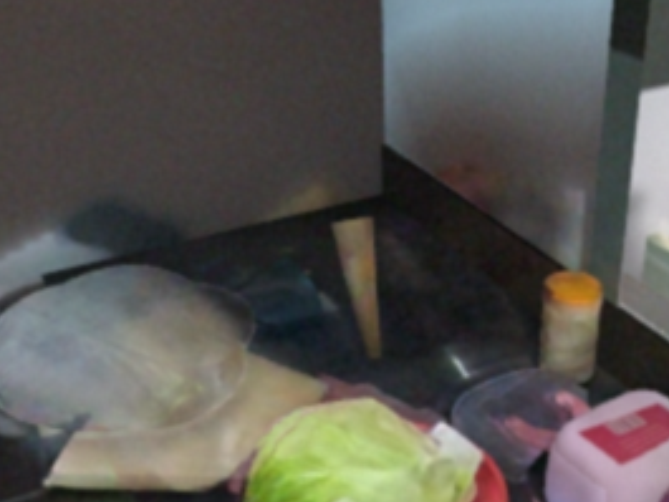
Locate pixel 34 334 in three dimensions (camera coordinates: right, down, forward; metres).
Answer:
(-0.350, 0.097, 1.141)

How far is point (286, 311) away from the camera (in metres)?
1.289

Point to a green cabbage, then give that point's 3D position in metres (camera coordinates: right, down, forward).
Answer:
(331,478), at (-0.001, 0.184, 0.771)

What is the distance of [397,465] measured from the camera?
0.786 meters

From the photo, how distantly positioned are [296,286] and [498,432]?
0.407m

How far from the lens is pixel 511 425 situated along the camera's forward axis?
1.021 meters

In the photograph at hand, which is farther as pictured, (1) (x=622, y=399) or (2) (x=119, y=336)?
(2) (x=119, y=336)

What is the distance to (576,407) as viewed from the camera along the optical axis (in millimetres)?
1026

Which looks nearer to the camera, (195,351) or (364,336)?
(195,351)

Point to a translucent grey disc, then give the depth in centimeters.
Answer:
(165,329), 112.6 centimeters

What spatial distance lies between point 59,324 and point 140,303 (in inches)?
3.73

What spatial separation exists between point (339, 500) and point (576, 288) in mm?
474

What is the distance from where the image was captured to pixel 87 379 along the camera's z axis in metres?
1.057

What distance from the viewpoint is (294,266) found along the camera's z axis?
1.416 metres

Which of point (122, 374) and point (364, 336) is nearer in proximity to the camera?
point (122, 374)

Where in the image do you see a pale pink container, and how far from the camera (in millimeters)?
[604,478], 878 millimeters

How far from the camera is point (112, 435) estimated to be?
107.7 cm

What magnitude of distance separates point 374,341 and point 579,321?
26.0cm

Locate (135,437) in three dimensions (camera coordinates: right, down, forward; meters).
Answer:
(-0.219, 0.206, 1.071)

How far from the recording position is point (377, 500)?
766 mm
